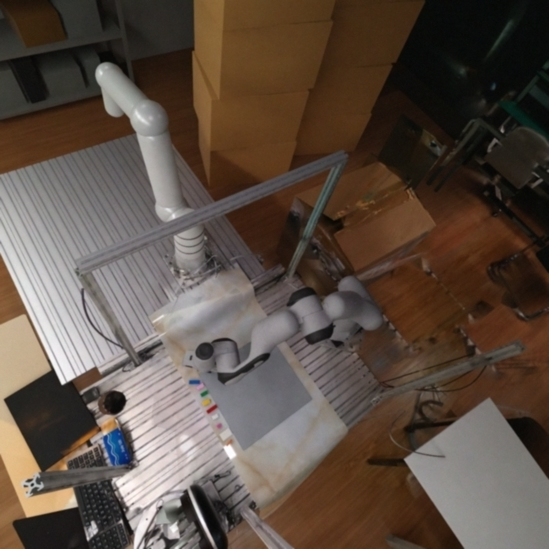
Question: camera to the laptop at (51, 437) distance pls
Reply in plain English.
Answer: It's 1.42 m away.

Question: camera to the dark round cylinder at (110, 401) distance pls
Reply in plain English.
Answer: Around 1.52 m.

Question: Camera distance of point (277, 304)? Reply in plain English.
Answer: I'd say 1.88 m.

Question: I want the one farther from the camera, point (251, 172) or point (175, 437). Reply in plain English.
Answer: That's point (251, 172).

